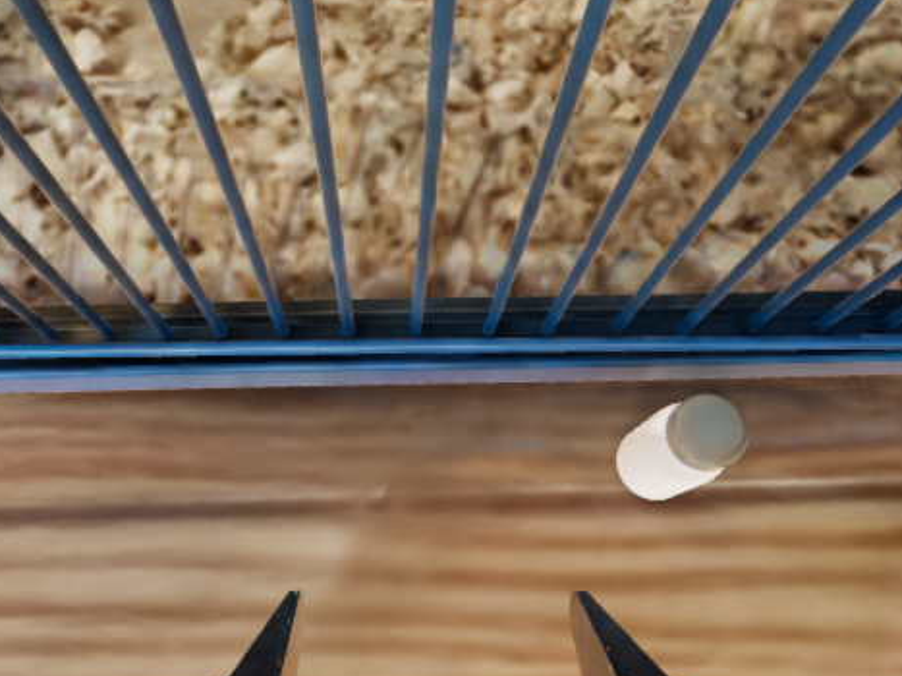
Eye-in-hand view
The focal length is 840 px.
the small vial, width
2.3 centimetres

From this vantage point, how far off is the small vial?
23.5 centimetres

